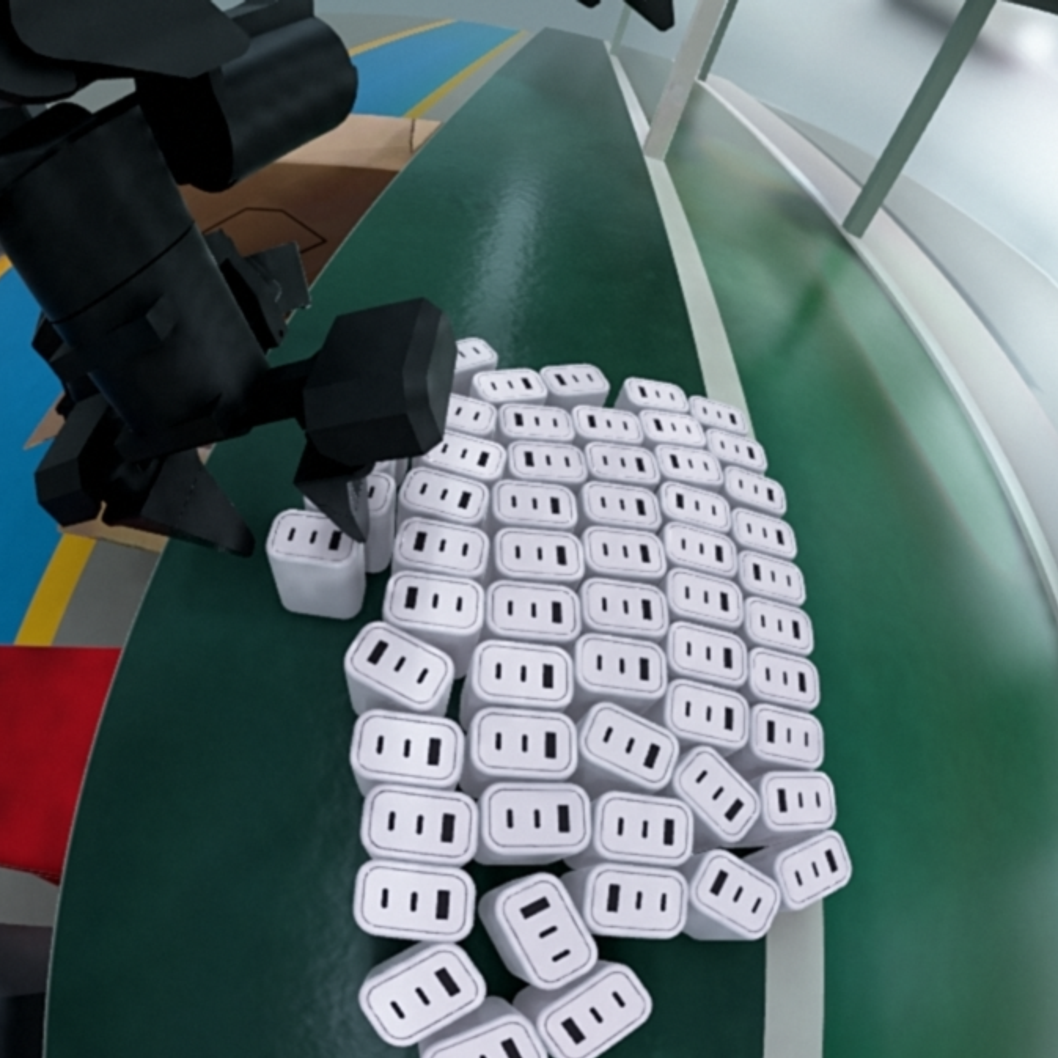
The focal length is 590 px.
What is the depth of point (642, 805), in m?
0.231
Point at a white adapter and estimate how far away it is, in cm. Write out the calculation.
Pixel: (458, 508)
Edge pixels: (397, 500), (488, 500)
Span in pixels = 488 - 397 = 91 px
Physical span ≈ 4.5 cm
Distance = focal length * physical span / span in pixels = 590 * 4.5 / 91 = 29.2 cm
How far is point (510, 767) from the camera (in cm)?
22.8
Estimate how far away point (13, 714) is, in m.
0.443
